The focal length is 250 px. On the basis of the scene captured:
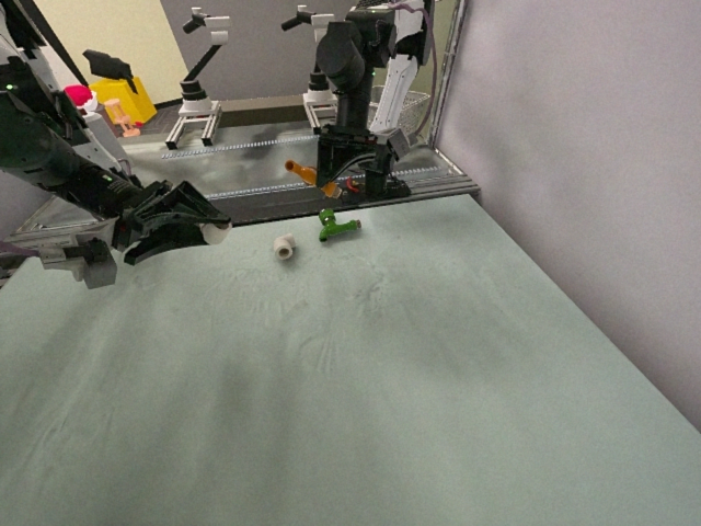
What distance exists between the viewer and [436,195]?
2.405ft

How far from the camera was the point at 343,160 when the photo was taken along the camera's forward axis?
1.491 feet

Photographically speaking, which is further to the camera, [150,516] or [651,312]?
[651,312]

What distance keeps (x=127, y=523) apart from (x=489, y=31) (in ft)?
3.670

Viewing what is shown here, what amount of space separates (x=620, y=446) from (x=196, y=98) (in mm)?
1516

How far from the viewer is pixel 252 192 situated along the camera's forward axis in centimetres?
73.4

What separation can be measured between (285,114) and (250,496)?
2106 mm

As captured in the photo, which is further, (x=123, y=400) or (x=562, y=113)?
(x=562, y=113)

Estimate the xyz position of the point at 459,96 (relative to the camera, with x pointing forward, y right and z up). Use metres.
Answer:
(0.776, 0.335, 0.510)

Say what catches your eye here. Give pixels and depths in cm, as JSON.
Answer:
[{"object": "orange water faucet", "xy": [311, 174], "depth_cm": 46.7}, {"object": "white pipe fitting", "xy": [279, 243], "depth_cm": 54.6}, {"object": "green water faucet", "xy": [328, 221], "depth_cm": 61.0}]

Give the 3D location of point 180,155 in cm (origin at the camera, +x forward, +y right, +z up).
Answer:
(89.2, -60.1, 38.1)

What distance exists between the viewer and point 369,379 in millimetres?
396

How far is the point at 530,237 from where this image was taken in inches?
24.19

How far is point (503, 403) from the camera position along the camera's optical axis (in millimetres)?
372

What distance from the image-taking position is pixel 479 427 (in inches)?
13.88

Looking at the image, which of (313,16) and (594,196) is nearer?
(594,196)

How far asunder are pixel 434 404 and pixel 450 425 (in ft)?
0.103

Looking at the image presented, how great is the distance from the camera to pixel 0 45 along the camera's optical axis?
0.944ft
